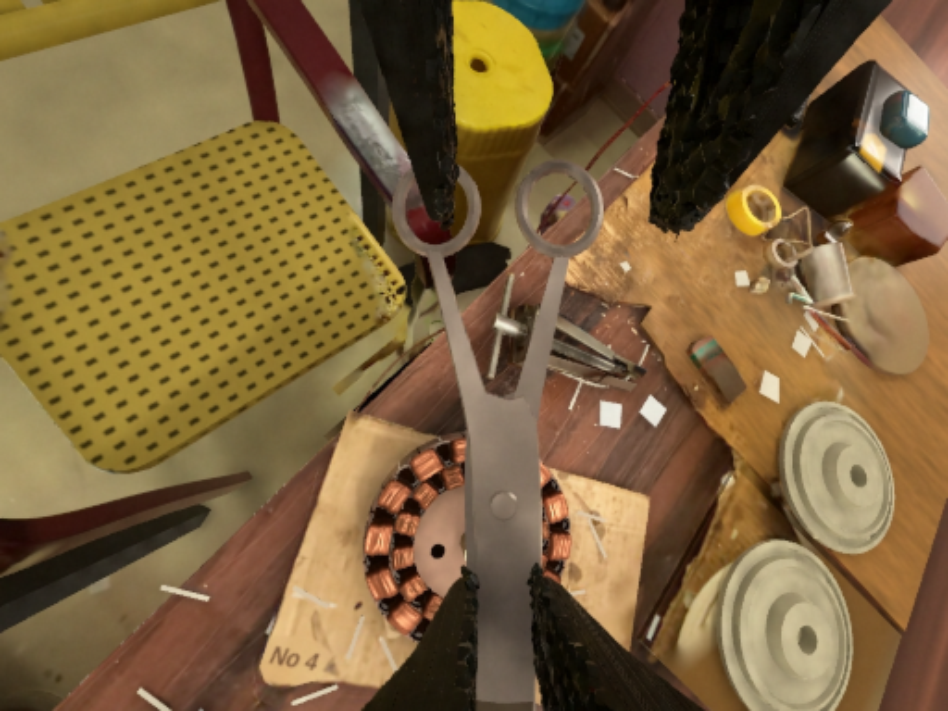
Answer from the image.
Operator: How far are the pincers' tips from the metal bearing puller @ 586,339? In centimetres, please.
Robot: 23.6
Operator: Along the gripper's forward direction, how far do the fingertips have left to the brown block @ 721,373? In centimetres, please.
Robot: 24.7
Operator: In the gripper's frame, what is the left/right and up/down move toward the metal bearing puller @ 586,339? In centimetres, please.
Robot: right: 8.4, up: 3.8
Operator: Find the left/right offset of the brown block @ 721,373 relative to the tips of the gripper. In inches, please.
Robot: right: 8.5
